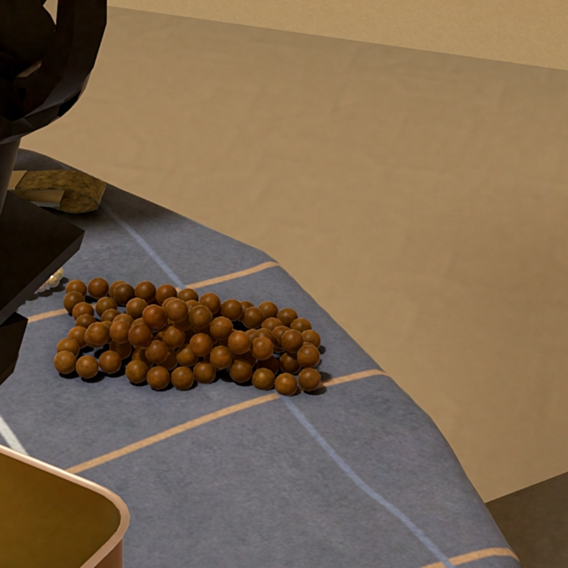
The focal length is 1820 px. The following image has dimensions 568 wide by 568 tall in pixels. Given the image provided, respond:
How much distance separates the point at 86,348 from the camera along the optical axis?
681 millimetres

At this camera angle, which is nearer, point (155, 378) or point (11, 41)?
point (11, 41)

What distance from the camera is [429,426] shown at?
2.124ft

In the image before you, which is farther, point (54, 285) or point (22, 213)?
point (54, 285)

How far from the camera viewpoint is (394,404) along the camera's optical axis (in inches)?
25.85

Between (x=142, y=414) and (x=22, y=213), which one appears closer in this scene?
(x=22, y=213)

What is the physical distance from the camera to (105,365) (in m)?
0.661

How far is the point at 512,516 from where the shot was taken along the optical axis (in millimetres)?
1219

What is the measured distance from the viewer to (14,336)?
0.428 meters

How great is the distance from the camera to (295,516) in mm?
599

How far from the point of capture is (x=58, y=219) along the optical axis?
43.5 cm

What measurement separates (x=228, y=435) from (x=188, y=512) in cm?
4.2

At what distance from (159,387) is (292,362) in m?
0.049

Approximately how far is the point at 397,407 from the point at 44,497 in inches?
6.31

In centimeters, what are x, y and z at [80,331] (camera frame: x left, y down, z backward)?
(7.6, 1.8, -67.5)

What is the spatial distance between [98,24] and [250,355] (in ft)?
1.118

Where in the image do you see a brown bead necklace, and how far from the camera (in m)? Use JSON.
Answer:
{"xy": [217, 347], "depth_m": 0.656}

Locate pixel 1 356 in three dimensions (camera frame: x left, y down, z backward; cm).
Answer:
(6.6, 1.7, -42.5)
